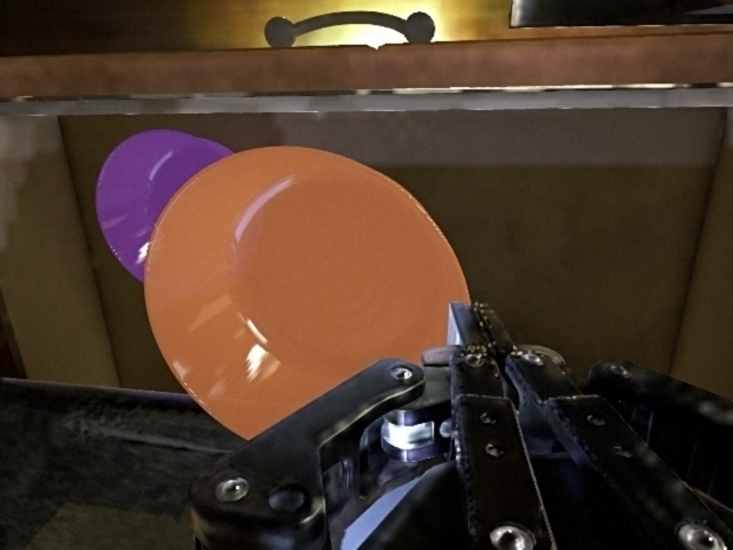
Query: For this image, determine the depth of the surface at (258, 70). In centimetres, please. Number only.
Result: 24.8
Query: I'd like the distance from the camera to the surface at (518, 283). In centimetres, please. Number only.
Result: 38.1
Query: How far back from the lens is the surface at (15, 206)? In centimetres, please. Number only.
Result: 36.3
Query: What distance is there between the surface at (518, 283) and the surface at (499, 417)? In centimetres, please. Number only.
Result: 29.7
